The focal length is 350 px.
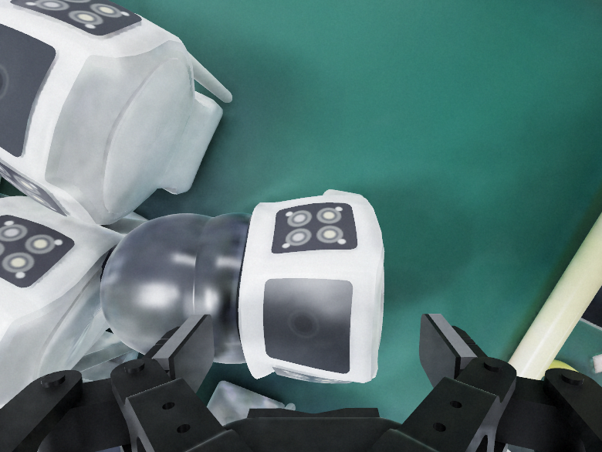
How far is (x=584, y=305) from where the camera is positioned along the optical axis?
0.266m

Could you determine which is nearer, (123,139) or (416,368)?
(123,139)

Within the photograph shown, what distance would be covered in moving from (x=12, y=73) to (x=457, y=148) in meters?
0.278

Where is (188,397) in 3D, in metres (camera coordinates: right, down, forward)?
(-0.025, 0.038, 0.078)

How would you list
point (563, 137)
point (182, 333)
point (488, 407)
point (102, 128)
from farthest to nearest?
point (563, 137) > point (102, 128) > point (182, 333) > point (488, 407)

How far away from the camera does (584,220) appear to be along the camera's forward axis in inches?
11.52

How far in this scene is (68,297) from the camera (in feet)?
0.561

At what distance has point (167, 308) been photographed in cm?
16.5

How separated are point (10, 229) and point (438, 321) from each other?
20.0cm

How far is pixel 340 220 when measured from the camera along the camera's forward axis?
0.167 m

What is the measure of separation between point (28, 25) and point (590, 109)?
366 mm

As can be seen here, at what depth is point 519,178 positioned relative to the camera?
28.9 cm

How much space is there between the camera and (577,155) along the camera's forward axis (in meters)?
0.285

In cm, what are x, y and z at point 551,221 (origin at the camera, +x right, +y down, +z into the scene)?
(22.0, -0.3, 29.3)

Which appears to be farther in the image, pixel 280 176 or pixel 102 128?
pixel 280 176

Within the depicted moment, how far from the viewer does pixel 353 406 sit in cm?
32.8

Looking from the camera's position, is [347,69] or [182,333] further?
[347,69]

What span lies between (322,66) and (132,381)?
0.260 metres

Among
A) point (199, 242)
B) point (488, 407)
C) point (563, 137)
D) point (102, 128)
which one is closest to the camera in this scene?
point (488, 407)

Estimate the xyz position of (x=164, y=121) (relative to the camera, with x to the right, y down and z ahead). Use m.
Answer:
(-0.073, -0.056, 0.201)

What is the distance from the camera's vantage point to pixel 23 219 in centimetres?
18.5

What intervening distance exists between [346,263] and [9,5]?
16.8cm

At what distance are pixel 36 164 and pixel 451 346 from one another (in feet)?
0.533
